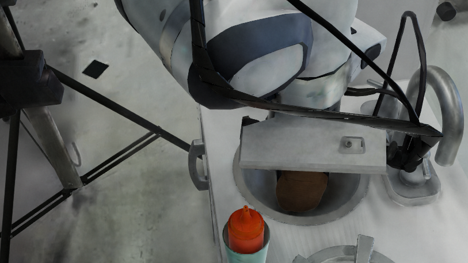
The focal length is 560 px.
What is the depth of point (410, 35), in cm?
71.9
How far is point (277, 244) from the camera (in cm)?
62.1
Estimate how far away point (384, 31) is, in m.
0.709
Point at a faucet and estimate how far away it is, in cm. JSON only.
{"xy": [446, 157], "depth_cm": 55.8}
